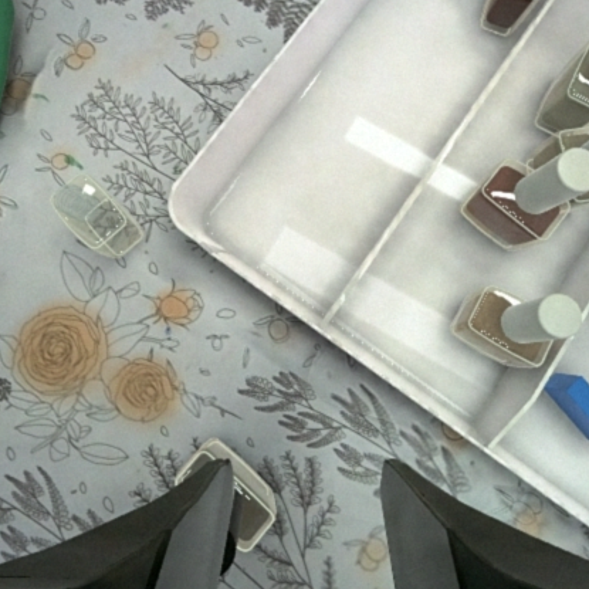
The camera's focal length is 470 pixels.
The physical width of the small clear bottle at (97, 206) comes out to twenty-one millimetres.
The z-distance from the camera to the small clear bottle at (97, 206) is one hundred eighty-seven millimetres.
